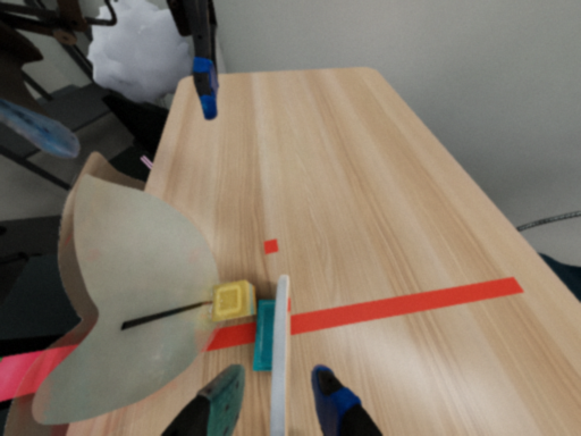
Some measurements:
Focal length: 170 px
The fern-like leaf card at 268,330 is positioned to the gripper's left.
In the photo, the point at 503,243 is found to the right of the gripper.
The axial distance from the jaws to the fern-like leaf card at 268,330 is 77 millimeters.
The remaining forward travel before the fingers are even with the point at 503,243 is 164 millimeters.
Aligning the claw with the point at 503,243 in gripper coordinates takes 334 millimeters to the right and 26 millimeters up.
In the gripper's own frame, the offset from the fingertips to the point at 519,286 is 317 millimeters to the right, 24 millimeters down and 128 millimeters forward.
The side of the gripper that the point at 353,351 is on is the right.
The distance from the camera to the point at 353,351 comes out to 192 millimeters.
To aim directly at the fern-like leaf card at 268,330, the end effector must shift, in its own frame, down.
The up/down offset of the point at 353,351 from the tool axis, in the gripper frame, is 78 millimeters down.
